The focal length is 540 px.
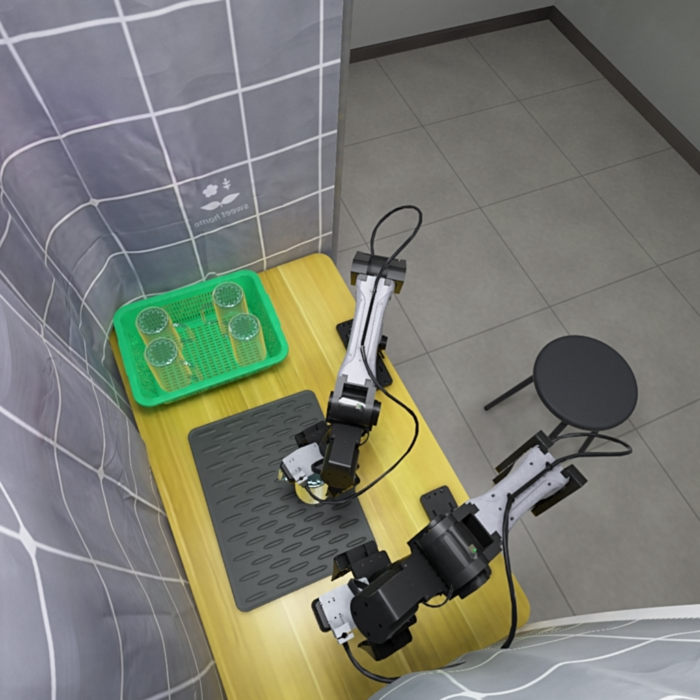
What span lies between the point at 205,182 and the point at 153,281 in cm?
30.9

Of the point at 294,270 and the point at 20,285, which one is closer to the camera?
the point at 20,285

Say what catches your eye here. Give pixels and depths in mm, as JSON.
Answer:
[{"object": "green plastic basket", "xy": [124, 328], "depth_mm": 1221}, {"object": "clear beer glass", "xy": [145, 323], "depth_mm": 1176}, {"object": "stool", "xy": [568, 372], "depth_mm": 1657}]

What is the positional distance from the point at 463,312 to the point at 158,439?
146.4cm

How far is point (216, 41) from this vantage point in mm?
860

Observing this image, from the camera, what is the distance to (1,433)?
52.2cm

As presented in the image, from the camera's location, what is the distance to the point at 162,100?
2.955ft

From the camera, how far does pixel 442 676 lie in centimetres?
55.3

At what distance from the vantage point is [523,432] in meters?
2.05

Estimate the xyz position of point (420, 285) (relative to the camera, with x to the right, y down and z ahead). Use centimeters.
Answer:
(30.8, -28.1, 234.1)

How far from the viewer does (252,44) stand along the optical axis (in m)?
0.89

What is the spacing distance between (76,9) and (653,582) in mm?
2175

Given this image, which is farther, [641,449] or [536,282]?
[536,282]

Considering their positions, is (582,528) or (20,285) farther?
(582,528)

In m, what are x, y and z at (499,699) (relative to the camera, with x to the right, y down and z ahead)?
(0.120, 0.281, 0.433)

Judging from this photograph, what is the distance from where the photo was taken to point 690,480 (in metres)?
2.00

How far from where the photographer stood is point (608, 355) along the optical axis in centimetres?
169.3

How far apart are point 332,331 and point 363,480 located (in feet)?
1.25
